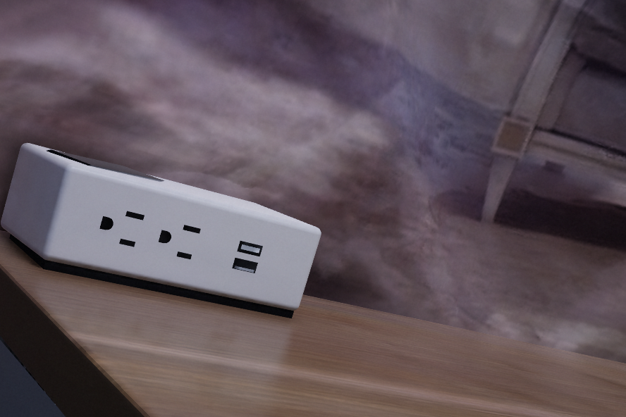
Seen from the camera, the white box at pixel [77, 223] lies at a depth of 46 cm.
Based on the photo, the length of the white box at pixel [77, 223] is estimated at 15 cm.
